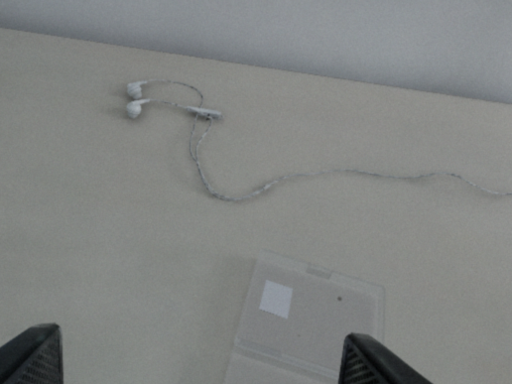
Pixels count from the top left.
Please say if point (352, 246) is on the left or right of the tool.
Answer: Right.
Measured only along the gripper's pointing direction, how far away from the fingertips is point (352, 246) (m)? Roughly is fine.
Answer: Around 0.30 m.
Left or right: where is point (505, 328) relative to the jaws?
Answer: Right.
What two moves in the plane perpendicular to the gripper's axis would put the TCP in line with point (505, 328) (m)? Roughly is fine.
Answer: 0.26 m to the right, 0.14 m down.
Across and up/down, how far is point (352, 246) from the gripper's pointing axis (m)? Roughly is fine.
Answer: 0.14 m to the right, 0.09 m down.
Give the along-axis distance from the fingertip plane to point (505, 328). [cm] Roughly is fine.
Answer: Around 24 cm.
